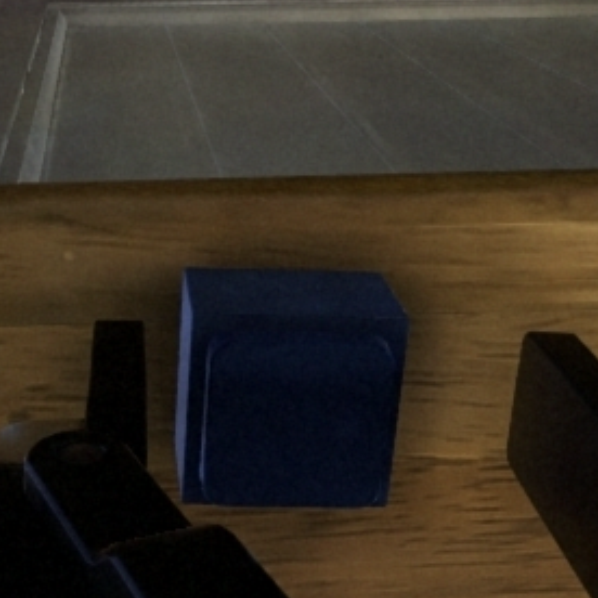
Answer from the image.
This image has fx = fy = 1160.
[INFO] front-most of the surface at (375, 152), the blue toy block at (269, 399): blue toy block at (269, 399)
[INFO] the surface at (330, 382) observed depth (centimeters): 16.8
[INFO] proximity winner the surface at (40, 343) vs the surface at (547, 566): surface at (40, 343)
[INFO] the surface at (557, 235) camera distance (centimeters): 19.6
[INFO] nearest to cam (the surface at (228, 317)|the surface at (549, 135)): surface at (228, 317)
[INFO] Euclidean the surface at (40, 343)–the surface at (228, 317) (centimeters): 3.7
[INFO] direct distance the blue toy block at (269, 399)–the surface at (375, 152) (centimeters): 20.7
